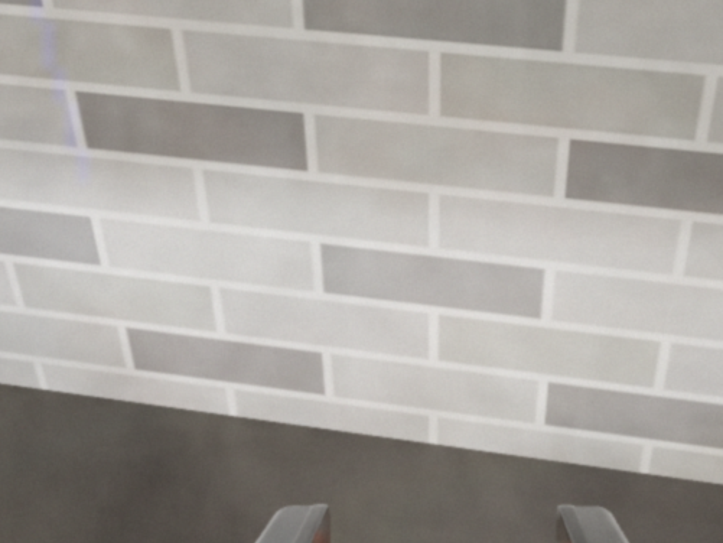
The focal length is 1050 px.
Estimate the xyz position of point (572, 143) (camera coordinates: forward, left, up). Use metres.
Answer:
(0.179, -0.037, 0.022)

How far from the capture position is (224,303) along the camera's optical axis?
0.724ft

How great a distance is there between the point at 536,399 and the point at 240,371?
0.212ft

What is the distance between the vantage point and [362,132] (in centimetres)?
18.8

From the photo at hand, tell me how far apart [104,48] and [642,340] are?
0.114 meters

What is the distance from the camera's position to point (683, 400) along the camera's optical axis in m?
0.206

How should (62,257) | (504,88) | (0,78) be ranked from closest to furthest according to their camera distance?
(504,88) → (0,78) → (62,257)

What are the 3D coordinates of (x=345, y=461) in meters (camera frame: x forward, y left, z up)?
(0.227, 0.003, -0.041)

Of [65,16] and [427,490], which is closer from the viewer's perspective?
[65,16]

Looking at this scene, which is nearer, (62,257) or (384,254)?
(384,254)

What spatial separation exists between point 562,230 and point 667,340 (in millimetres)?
32

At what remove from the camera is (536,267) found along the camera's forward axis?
7.71 inches

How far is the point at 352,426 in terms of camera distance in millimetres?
233

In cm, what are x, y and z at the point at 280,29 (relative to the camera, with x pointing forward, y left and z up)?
(18.0, 1.4, 4.1)

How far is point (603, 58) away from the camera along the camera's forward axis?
0.168 metres

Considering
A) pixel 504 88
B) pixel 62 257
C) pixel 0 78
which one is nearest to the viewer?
pixel 504 88

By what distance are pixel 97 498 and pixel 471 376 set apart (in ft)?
0.266

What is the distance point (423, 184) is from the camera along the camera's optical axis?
191 millimetres

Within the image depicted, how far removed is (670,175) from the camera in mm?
177

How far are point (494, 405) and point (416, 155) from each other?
0.061 m

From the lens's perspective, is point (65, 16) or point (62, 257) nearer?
point (65, 16)

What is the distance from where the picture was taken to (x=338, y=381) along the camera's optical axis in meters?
0.226
